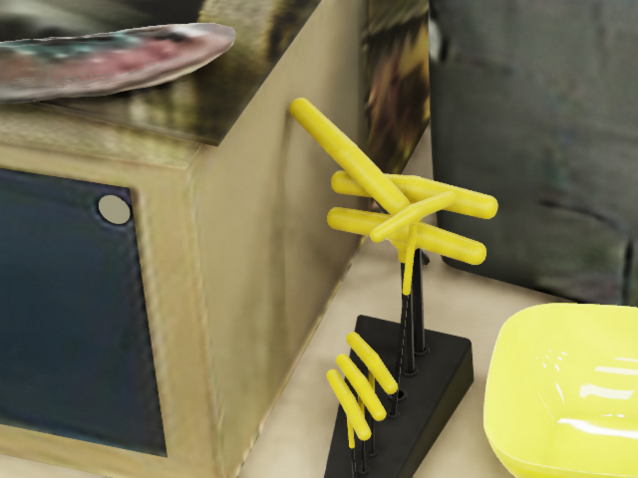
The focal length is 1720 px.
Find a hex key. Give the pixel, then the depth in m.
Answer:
(428,208), 1.250 m

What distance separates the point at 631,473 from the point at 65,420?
1.459 ft

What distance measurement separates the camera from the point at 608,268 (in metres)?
1.481

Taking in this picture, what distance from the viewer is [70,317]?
1.279m

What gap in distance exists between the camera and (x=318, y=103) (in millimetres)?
1415

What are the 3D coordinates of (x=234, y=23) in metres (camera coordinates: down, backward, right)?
(-0.165, -1.310, -0.064)

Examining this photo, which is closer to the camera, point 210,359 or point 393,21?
point 210,359

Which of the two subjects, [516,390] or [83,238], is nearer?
[83,238]

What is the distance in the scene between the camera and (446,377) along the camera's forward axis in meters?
1.384

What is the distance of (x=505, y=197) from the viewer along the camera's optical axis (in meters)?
1.496

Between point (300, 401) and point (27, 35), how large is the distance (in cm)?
37.9

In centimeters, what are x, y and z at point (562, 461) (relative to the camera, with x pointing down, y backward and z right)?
(17.6, -135.3, 19.2)

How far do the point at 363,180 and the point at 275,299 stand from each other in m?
0.145

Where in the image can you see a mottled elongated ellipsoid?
[41,67]

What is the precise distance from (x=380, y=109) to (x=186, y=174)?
1.507 ft

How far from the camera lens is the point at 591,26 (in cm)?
139.5

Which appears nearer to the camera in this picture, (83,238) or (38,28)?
(83,238)

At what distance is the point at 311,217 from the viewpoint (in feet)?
4.739

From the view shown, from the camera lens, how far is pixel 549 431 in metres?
1.381
